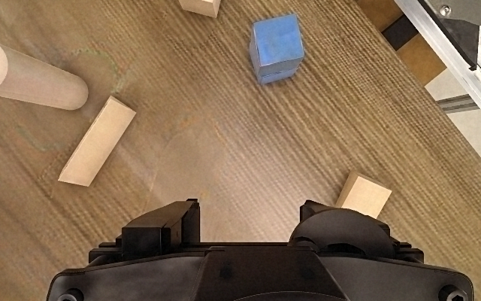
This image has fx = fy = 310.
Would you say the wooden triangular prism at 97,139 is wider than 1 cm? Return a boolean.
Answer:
True
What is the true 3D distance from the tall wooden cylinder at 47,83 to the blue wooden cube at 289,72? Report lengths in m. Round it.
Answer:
About 0.17 m, straight-line.
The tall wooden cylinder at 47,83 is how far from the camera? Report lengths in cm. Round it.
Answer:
Maybe 20 cm.
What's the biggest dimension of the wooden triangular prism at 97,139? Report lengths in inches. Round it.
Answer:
Roughly 3 in.
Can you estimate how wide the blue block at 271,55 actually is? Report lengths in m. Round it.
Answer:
About 0.03 m across.
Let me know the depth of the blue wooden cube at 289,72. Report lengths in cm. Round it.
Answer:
Looks like 24 cm.
